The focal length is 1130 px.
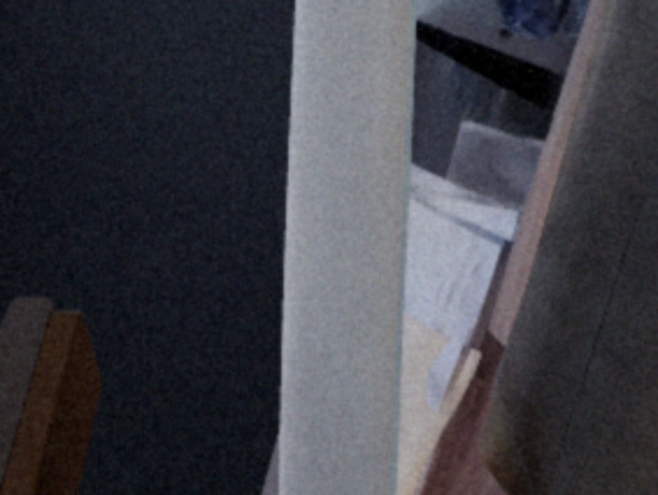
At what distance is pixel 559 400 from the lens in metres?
0.54

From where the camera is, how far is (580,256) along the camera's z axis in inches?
22.34

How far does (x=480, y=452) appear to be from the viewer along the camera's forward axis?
0.72 m

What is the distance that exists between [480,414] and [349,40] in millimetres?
1112

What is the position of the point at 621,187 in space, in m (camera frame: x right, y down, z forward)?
(0.137, -0.028, 0.522)

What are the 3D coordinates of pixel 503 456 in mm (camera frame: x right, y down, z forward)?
(100, 120, 641)

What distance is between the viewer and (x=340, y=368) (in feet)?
0.56

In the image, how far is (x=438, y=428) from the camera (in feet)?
3.95

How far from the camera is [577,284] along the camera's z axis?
1.831ft

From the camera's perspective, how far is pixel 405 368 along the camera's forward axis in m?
1.50

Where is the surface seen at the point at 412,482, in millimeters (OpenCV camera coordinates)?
(91, 253, 1207)

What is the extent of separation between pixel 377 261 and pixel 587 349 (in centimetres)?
38.2

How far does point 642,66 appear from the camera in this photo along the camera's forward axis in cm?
54.4

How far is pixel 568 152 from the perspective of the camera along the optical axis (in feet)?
2.32
